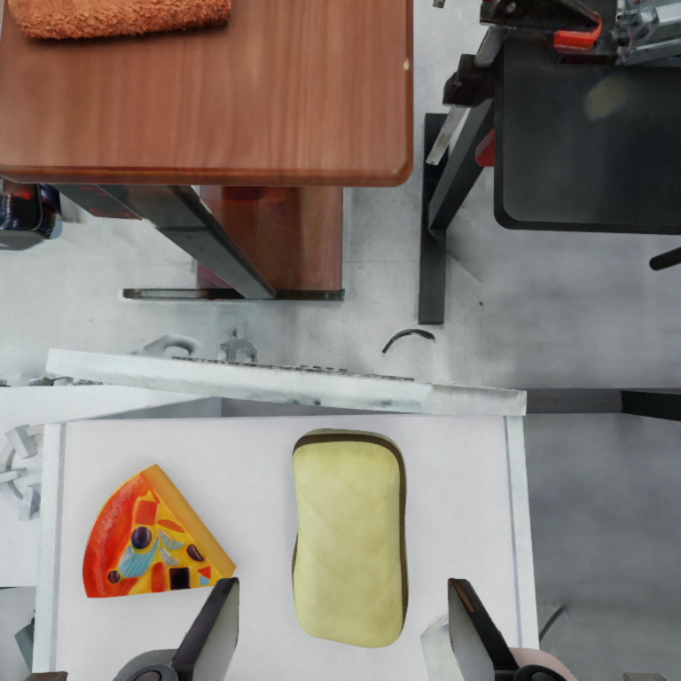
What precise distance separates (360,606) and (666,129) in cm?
46.6

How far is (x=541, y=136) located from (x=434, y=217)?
0.619 meters

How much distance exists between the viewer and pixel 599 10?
0.336m

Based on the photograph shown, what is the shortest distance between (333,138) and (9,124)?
26.6 cm

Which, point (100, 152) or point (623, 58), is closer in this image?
point (100, 152)

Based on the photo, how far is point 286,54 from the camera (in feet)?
0.979

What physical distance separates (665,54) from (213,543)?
52.7cm

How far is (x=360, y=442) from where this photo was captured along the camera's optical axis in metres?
0.154

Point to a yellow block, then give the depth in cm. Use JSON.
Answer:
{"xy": [339, 601], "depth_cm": 13.8}

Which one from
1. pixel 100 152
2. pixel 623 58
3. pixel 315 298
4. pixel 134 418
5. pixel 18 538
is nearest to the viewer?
pixel 134 418

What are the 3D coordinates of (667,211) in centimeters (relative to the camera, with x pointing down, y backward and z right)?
(-11.8, -32.9, 29.9)

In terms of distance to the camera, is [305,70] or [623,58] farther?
[623,58]

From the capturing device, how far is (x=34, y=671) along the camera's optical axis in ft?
0.591

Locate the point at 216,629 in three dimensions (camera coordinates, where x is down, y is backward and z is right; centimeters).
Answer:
(7.7, -9.6, -3.3)

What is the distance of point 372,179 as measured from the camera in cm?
29.6

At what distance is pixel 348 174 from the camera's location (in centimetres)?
29.2

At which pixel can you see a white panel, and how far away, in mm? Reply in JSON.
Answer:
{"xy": [477, 403], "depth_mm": 166}

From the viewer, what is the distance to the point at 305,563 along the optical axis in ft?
0.473

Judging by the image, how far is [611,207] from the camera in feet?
1.082
